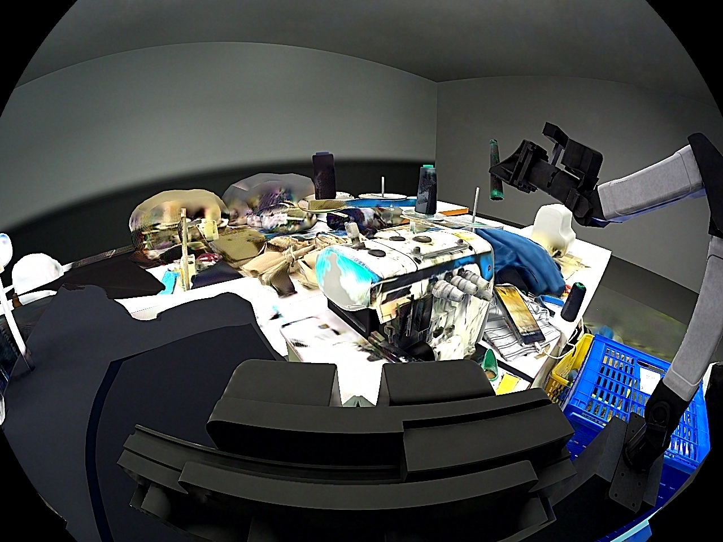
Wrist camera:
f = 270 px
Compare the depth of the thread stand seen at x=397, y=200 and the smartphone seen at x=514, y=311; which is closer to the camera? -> The smartphone.
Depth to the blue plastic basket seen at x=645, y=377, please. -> 38.8 centimetres.
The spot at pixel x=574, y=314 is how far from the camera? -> 52.8 centimetres.
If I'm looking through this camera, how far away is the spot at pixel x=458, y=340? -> 35.8 centimetres.
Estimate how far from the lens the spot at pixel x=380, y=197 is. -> 68.9 centimetres.
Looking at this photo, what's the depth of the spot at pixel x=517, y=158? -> 45.2 centimetres.
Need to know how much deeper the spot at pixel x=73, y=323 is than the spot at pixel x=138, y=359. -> 5.1 centimetres.
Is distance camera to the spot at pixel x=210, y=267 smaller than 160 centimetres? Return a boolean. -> True
